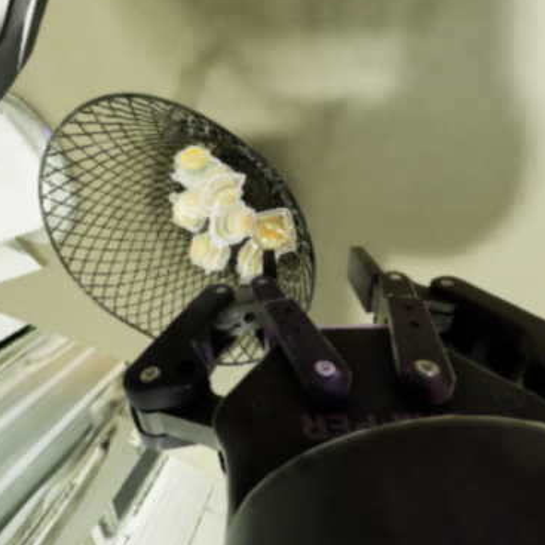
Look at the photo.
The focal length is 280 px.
As seen by the hand camera, should the hand move up or down to line up on the spot at pixel (279, 119)? Answer: Looks like up.
Gripper frame: the spot at pixel (380, 46)'s up/down offset from the tool axis? Answer in m. Answer: A correction of 0.12 m up.
What's the depth to the packaged food @ (222, 233)? Answer in m. Answer: Maybe 0.24 m.
lateral delta fingertips to the packaged food @ (222, 233)
Answer in m. Answer: Just about 0.06 m left.
sideways move needed to align with the spot at pixel (380, 46)? Answer in m. Answer: Should be 0.05 m right.
Should the hand be moved left or right to match up with the spot at pixel (279, 119)? Answer: That's left.
